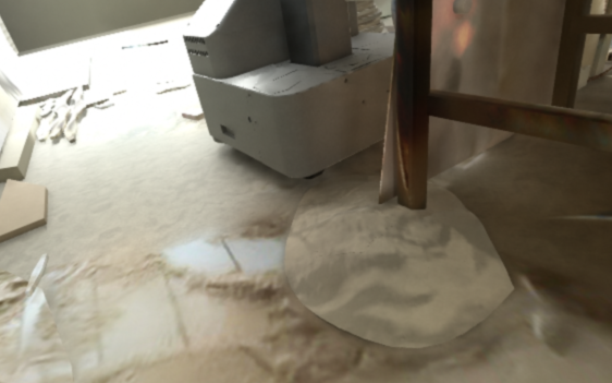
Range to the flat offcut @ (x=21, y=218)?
1012 mm
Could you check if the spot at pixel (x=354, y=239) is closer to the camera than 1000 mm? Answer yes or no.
Yes
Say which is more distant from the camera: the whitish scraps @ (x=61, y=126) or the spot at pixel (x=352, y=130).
The whitish scraps @ (x=61, y=126)
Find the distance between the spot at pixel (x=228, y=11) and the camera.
958 mm
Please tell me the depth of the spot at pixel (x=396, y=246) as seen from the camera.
654 mm
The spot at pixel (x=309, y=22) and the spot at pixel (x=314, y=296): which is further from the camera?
The spot at pixel (x=309, y=22)
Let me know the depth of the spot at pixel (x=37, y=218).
997 mm
